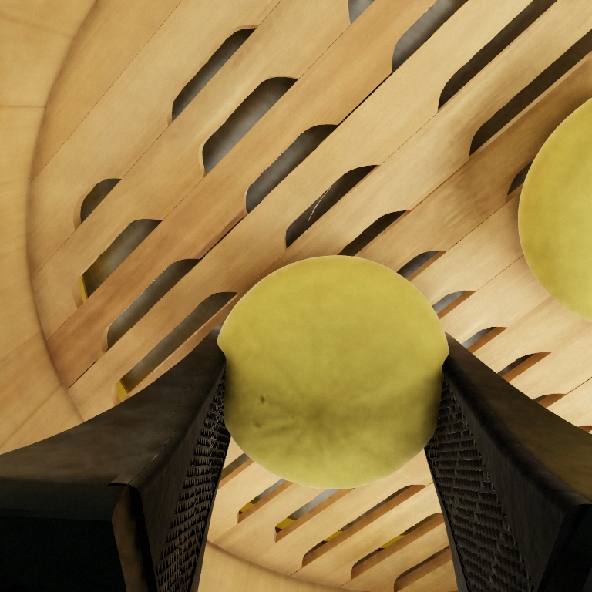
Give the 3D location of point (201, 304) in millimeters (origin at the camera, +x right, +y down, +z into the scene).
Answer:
(-31, 3, 162)

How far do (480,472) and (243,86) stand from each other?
9.5 cm

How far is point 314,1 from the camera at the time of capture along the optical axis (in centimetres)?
10.7

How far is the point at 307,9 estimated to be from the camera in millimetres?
108

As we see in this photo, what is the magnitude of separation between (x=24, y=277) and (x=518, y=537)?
0.126 m

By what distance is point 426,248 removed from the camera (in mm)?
124

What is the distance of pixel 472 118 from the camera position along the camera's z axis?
0.370ft

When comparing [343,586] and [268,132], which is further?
[343,586]

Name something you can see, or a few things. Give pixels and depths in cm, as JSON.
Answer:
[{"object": "yellow steamed bun", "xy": [301, 406], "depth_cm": 9.4}]

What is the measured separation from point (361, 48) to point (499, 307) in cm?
7.2

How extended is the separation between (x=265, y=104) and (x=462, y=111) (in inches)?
2.20

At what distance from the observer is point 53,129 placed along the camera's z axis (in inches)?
4.72

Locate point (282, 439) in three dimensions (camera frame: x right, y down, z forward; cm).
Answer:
(-0.3, 2.9, 10.0)

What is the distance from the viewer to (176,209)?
0.124 m

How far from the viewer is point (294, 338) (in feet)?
0.311

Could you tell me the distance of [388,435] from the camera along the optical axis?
0.098 meters

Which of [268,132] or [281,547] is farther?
[281,547]

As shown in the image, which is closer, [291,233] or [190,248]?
[190,248]
